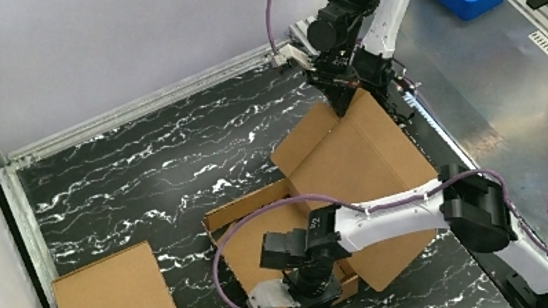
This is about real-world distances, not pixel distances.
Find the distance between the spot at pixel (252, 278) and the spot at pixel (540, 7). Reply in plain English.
Taking depth into account, the spot at pixel (252, 278) and the spot at pixel (540, 7) are 101 cm apart.

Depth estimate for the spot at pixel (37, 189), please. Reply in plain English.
The depth of the spot at pixel (37, 189) is 161 cm.

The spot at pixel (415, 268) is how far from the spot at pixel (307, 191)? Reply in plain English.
Measured point to point, the spot at pixel (307, 191) and the spot at pixel (415, 268) are 26 cm apart.

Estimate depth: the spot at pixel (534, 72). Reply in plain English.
The depth of the spot at pixel (534, 72) is 170 cm.

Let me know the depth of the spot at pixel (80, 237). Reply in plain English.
The estimated depth of the spot at pixel (80, 237) from the camera is 154 cm.

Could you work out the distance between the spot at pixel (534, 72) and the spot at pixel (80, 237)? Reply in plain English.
The real-world distance between the spot at pixel (534, 72) and the spot at pixel (80, 237) is approximately 107 cm.

